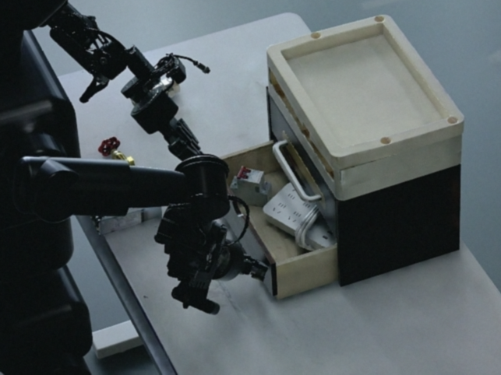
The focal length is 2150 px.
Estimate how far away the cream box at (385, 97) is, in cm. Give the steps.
Real span: about 28.1 cm
Endpoints: (291, 128), (438, 81)
Apparent span = sqrt((438 - 291)^2 + (128 - 81)^2) = 154 px
Depth = focal length * real span / apparent span = 2150 * 28.1 / 154 = 392.3 cm
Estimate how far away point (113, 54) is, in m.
3.87
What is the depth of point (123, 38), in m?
5.70
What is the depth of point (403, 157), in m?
3.78
